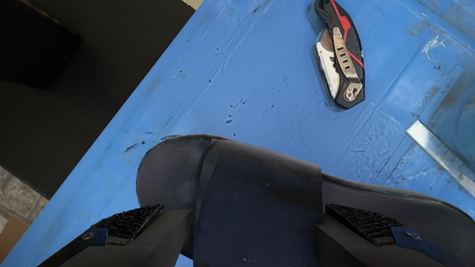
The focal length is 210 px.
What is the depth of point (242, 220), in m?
0.122
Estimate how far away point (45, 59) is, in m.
0.421
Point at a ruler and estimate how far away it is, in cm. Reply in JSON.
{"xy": [468, 179], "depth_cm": 21.9}
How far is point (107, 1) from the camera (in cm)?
46.7
